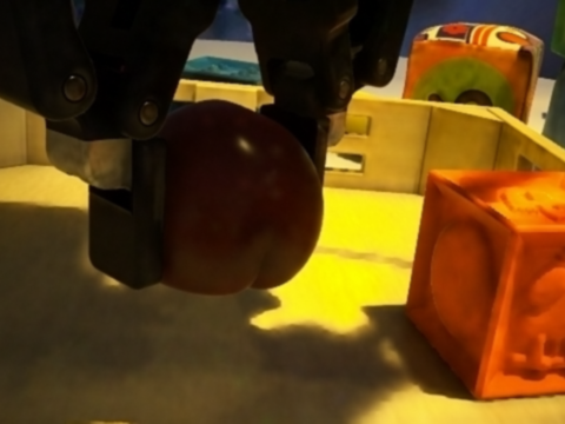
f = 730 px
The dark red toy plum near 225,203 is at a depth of seven inches.
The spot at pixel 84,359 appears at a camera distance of eight inches.
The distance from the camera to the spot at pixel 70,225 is twelve inches.
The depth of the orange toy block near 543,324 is eight inches.
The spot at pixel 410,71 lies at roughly eighteen inches from the camera.
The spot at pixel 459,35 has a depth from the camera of eighteen inches.
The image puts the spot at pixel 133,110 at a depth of six inches.
